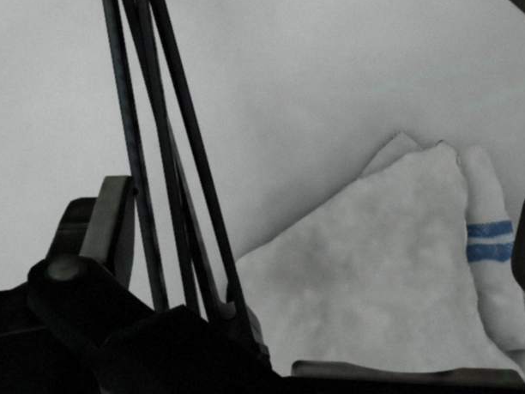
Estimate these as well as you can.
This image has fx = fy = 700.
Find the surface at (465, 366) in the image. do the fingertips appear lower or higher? Higher.
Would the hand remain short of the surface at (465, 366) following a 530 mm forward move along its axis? No.
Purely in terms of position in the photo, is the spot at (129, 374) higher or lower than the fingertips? Lower.
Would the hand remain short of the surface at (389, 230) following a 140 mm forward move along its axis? Yes.
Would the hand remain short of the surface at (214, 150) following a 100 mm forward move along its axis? Yes.
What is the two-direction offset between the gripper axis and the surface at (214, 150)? 12 mm to the left, 125 mm down.
